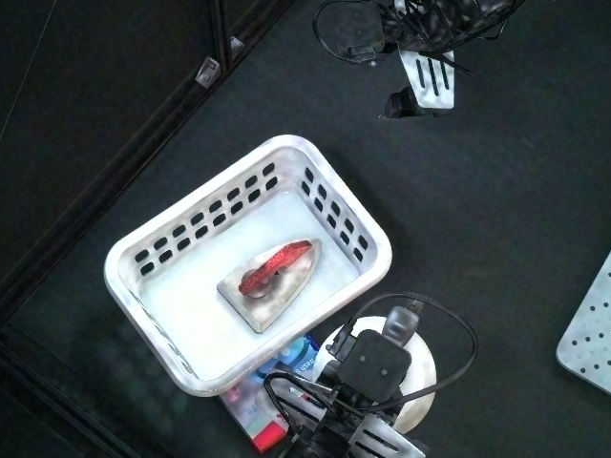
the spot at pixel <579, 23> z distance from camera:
5 ft
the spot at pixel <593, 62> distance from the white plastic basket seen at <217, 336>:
2 ft
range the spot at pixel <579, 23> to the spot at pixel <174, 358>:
2 ft
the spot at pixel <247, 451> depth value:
5 ft
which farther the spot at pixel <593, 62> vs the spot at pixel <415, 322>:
the spot at pixel <593, 62>
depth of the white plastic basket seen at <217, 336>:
5 ft
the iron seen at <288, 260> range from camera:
5 ft
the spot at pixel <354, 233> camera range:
5 ft
